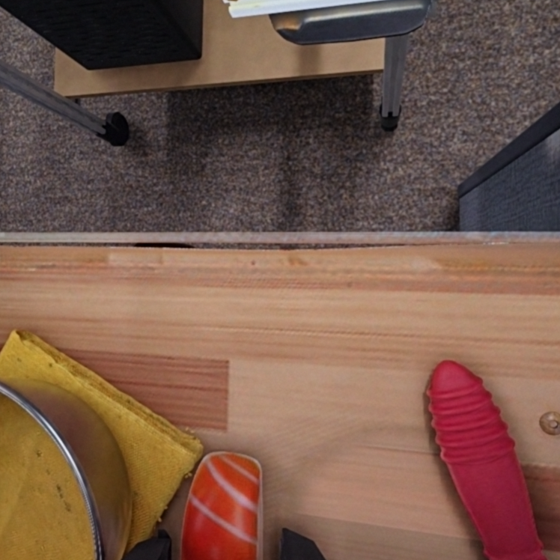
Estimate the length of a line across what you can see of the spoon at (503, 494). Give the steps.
Actual size ≈ 2.1 cm
Endpoints: (466, 510), (526, 485)
Size in pixels = sqrt((526 - 466)^2 + (510 - 485)^2) = 65 px
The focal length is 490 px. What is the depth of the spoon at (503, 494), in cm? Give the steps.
Depth = focal length * actual size / size in pixels = 490 * 2.1 / 65 = 15.8 cm
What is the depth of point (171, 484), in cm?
19.6
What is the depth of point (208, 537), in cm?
17.1
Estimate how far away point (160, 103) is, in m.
0.792
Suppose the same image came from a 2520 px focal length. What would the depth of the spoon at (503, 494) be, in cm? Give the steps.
Depth = focal length * actual size / size in pixels = 2520 * 2.1 / 65 = 81.4 cm
